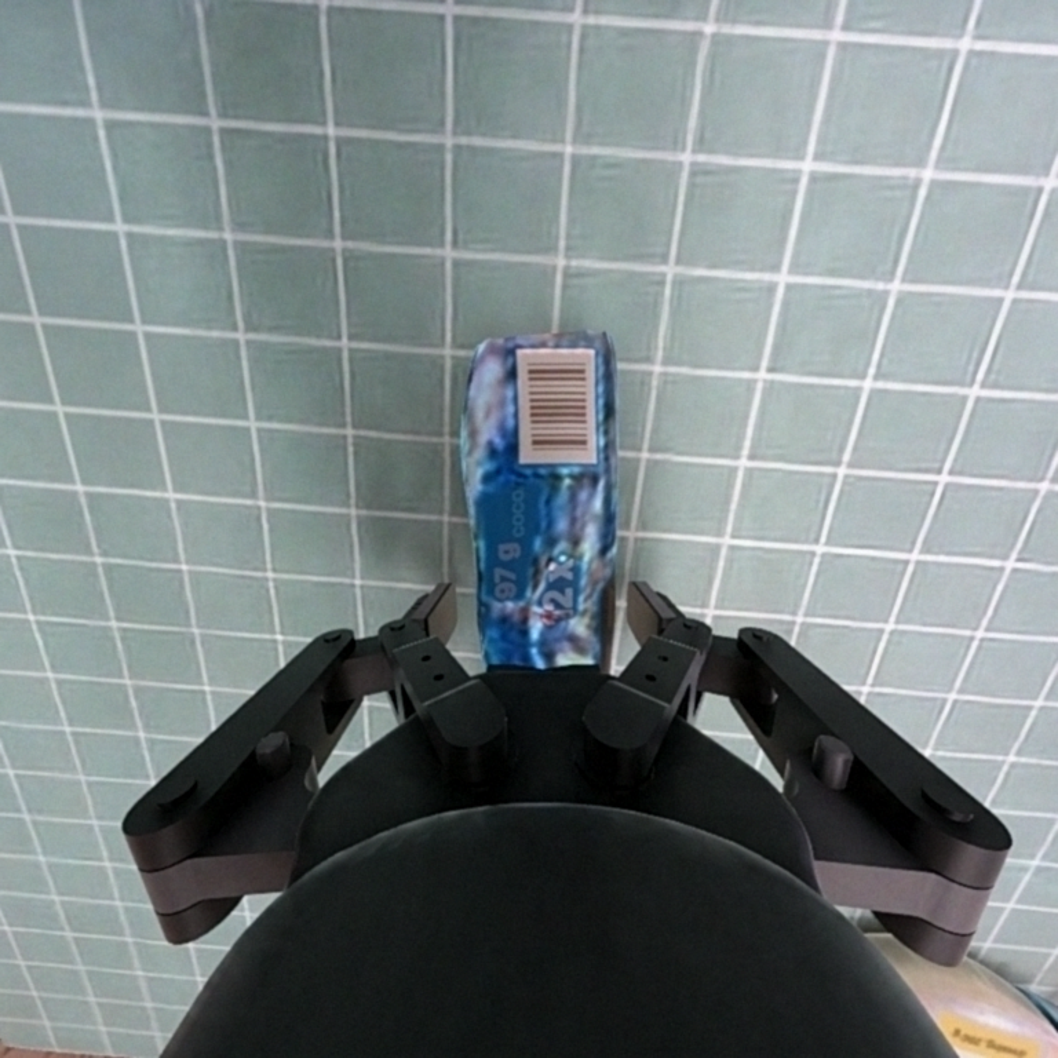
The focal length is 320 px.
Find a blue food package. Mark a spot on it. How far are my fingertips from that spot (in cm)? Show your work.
Where the fingertips would meet: pixel (541, 601), depth ≈ 15.4 cm
Blue food package: pixel (540, 467), depth ≈ 11.2 cm
Ahead = object depth - fingertip depth = 11.2 - 15.4 = -4.2 cm
Right of the fingertips ≈ -0.2 cm
Down from the fingertips ≈ -5.5 cm
Straight-line distance = sqrt(ahead^2 + right^2 + down^2) = sqrt((-4.2)^2 + (-0.2)^2 + (-5.5)^2) = 6.9 cm
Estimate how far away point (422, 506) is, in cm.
16.1
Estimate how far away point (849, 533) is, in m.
0.158
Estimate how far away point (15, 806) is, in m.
0.215
